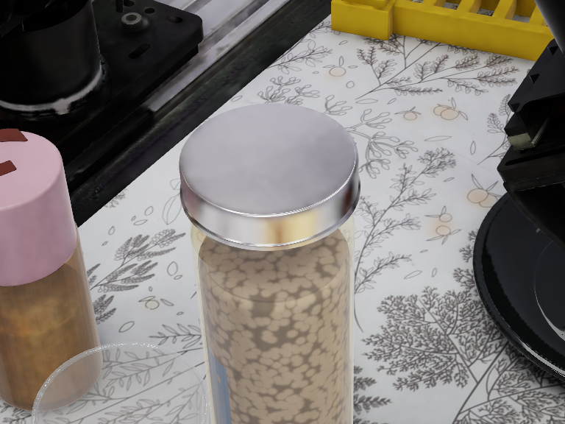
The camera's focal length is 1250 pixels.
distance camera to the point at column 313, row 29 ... 71.5 centimetres
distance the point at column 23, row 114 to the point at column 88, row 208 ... 6.1 centimetres
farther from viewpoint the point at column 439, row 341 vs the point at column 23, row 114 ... the point at column 23, row 114
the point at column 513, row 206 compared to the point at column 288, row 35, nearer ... the point at column 513, row 206
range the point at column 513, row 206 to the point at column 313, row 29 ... 19.7 centimetres
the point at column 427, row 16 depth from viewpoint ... 69.1 centimetres
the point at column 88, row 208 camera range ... 62.2 centimetres
